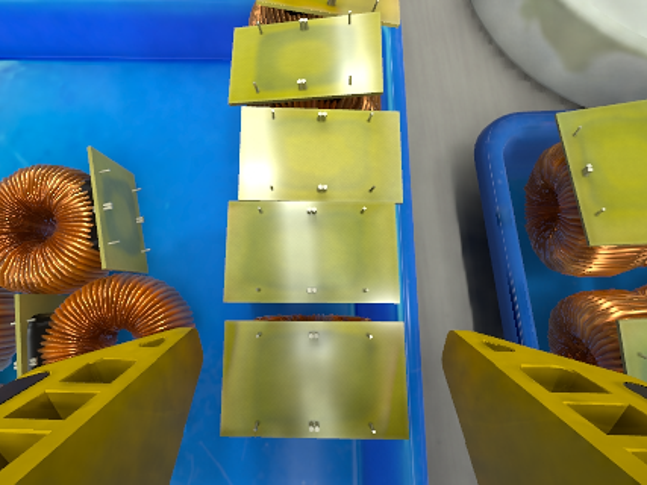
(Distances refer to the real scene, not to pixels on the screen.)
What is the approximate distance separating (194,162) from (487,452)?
15.5 cm

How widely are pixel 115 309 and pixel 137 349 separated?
0.160 feet

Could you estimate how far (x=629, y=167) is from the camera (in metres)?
0.106

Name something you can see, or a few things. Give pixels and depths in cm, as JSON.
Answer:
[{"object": "coil", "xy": [312, 373], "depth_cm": 8.4}]

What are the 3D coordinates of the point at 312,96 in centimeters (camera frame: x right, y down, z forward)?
(-0.4, -4.7, 9.8)

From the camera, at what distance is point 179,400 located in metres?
0.080

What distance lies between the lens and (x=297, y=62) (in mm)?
101

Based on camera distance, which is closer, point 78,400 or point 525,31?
point 78,400

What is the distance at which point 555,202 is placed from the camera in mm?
140

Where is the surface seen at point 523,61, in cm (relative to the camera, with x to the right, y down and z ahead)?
(10.4, -9.5, 17.1)

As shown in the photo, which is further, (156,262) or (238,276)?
(156,262)

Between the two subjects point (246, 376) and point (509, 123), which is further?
point (509, 123)

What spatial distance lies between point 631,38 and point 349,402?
185 mm

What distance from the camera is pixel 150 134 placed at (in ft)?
0.490

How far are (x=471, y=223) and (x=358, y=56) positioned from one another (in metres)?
0.100

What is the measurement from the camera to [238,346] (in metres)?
0.084

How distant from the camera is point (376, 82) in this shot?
0.097m

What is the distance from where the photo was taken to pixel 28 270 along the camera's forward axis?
0.108 metres
